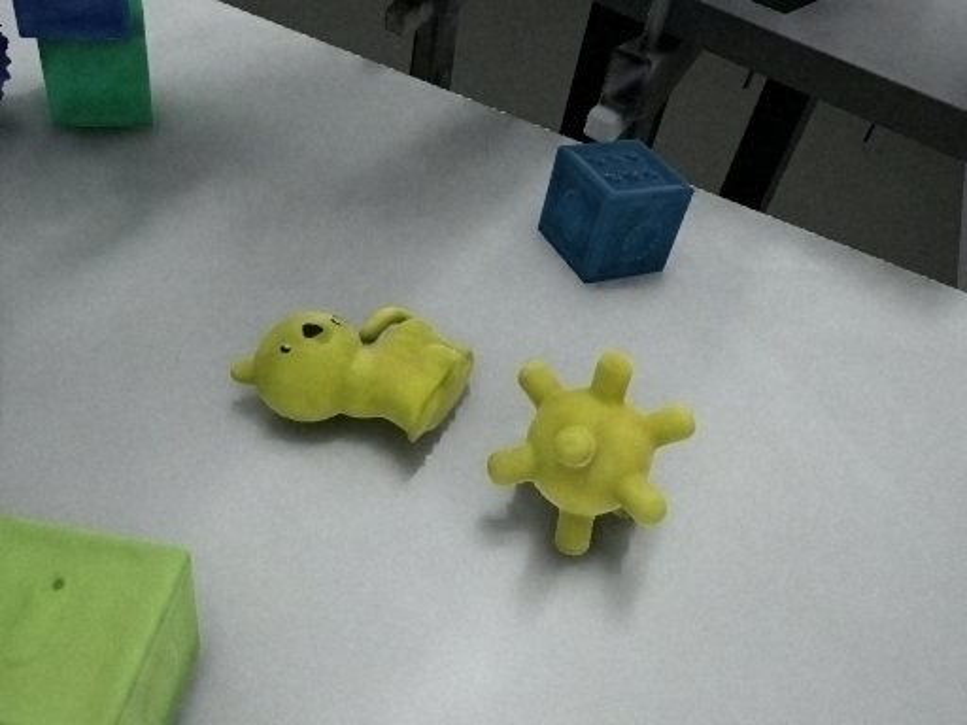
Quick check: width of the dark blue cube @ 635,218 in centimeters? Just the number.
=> 7.5
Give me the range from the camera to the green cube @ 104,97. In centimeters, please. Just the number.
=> 46.5
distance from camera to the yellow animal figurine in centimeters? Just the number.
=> 31.2
